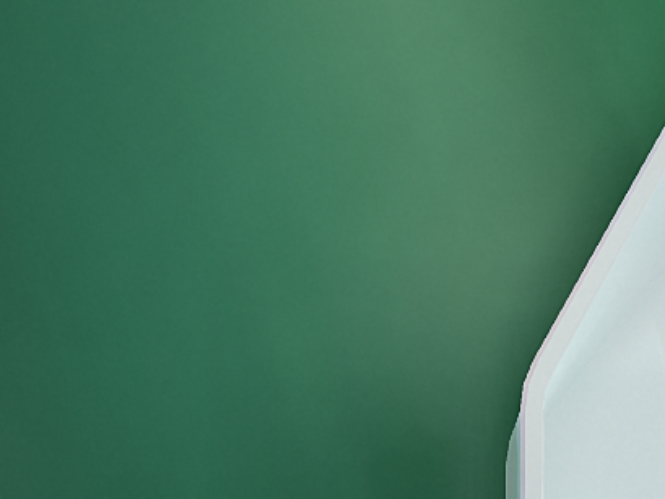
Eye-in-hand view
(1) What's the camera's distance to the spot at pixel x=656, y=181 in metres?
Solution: ~0.128 m
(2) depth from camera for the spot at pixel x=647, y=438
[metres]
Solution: ~0.155 m
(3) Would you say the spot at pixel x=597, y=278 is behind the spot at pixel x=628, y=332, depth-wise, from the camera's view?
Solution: nope
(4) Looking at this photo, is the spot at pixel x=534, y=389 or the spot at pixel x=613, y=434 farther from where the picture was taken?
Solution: the spot at pixel x=613, y=434
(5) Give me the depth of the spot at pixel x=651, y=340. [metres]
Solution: ~0.156 m
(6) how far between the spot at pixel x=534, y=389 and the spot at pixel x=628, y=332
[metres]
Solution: ~0.040 m
